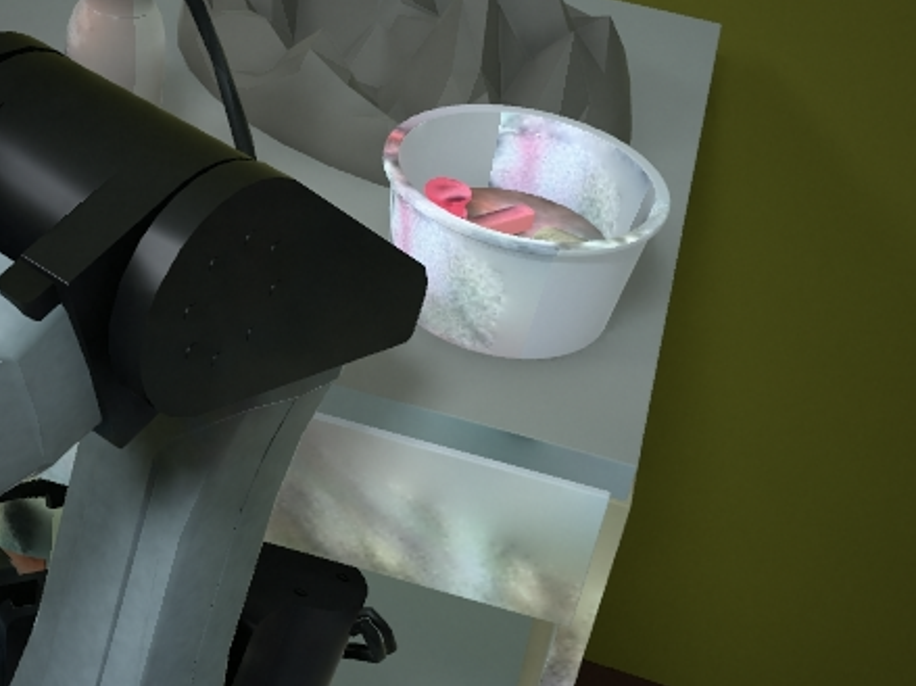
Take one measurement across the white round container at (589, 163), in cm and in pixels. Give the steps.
Actual size ≈ 8.5 cm
Edge pixels: (390, 231), (656, 231)
Apparent size = 656 − 390 = 266 px
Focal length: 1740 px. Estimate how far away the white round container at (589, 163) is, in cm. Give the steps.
Distance from the camera = focal length × actual size ÷ apparent size = 1740 × 8.5 ÷ 266 = 55.6 cm
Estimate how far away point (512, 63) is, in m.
0.682
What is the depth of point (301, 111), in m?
0.658
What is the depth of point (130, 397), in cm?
41.4
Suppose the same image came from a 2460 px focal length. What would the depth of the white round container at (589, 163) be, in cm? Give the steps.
Distance from the camera = focal length × actual size ÷ apparent size = 2460 × 8.5 ÷ 266 = 78.6 cm
